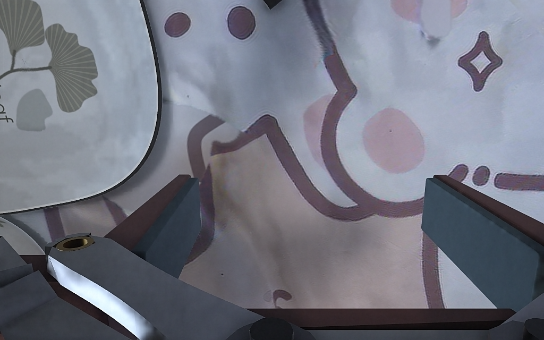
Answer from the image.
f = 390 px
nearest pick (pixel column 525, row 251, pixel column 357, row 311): Pixel column 357, row 311.
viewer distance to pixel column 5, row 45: 256 mm.
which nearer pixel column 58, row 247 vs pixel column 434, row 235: Pixel column 58, row 247.
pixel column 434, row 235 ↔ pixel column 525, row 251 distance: 46 mm.
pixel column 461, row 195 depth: 114 mm.
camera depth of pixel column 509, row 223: 92 mm.
